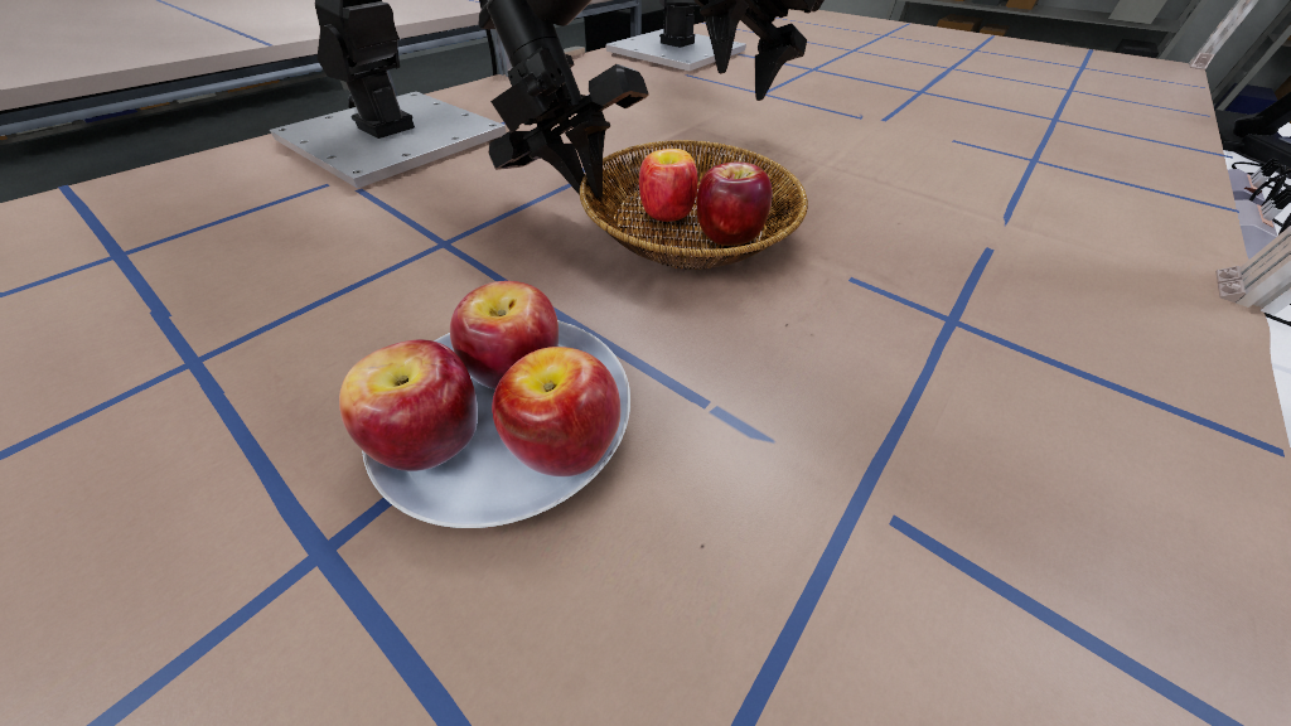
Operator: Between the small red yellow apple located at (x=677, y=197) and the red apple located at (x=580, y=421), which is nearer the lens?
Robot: The red apple.
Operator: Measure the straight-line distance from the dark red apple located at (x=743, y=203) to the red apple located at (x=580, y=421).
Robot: Around 29.4 cm.
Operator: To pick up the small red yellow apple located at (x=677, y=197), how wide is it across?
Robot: Around 6.3 cm.
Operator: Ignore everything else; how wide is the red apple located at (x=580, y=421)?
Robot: Around 8.0 cm.
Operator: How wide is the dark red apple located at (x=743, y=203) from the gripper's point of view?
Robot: Around 7.6 cm.
